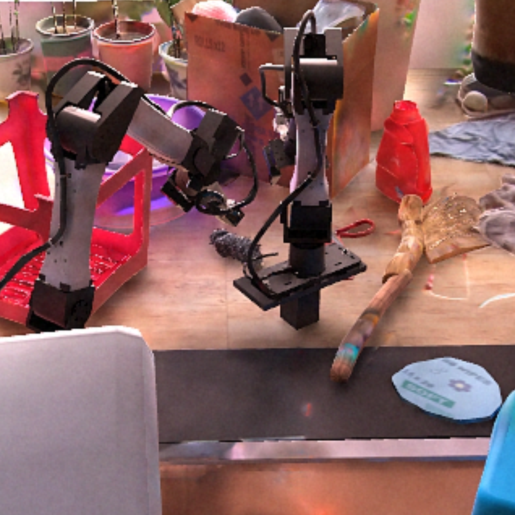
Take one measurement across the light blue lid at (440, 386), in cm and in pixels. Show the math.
Physical size ≈ 17.5 cm
Edges: (396, 374), (500, 403)
Size in the image = √((500 - 396)² + (403 - 374)²) = 108 px
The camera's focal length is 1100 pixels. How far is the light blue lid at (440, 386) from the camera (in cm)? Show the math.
Distance from the camera = focal length × physical size / size in the image = 1100 × 17.5 / 108 = 178.2 cm
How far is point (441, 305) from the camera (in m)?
2.032
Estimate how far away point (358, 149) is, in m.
2.422
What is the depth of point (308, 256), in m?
1.879
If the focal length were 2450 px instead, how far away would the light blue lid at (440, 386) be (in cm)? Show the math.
Distance from the camera = focal length × physical size / size in the image = 2450 × 17.5 / 108 = 397.0 cm
